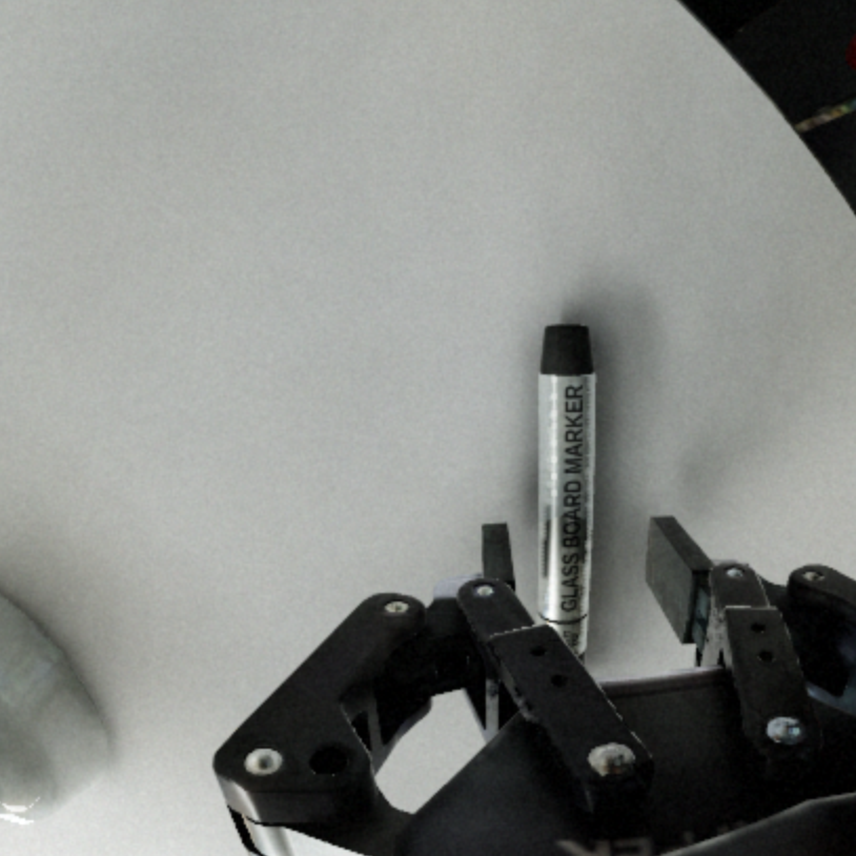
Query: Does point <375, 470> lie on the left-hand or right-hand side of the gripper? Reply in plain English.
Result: Easy: left.
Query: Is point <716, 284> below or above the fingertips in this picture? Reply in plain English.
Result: In the picture, point <716, 284> is above the fingertips.
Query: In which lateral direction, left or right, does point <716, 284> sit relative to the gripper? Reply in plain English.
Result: Right, that's it.
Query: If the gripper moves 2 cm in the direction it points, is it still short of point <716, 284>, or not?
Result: No.
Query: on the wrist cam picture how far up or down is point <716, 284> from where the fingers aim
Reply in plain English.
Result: About 7.8 cm up.
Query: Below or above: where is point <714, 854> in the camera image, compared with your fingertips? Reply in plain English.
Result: In the camera image, point <714, 854> is below the fingertips.
